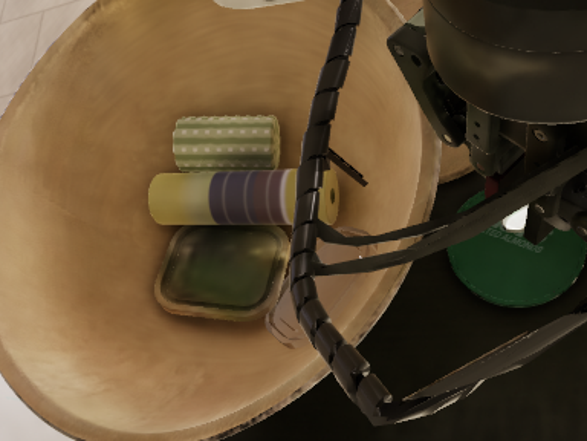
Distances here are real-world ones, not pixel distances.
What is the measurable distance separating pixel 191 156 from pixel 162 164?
54mm

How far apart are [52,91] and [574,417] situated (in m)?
0.413

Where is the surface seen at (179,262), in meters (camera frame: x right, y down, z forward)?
(-0.089, 0.033, 0.469)

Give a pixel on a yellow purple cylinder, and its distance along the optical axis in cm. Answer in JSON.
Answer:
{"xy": [252, 192], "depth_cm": 43.2}

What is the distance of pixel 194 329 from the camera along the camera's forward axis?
17.60 inches

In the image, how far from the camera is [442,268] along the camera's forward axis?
43.7 cm

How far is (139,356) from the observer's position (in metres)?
0.414

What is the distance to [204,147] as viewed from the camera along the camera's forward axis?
44.7cm

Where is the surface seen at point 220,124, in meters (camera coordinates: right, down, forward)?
(-0.054, -0.072, 0.451)

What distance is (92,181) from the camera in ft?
1.543

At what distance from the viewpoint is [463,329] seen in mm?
417

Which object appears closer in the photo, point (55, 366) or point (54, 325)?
point (55, 366)

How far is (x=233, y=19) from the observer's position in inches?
17.28

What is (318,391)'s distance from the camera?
0.434 metres

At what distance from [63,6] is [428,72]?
191.4 cm

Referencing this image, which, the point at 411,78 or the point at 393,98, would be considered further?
the point at 393,98

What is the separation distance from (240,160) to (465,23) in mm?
308
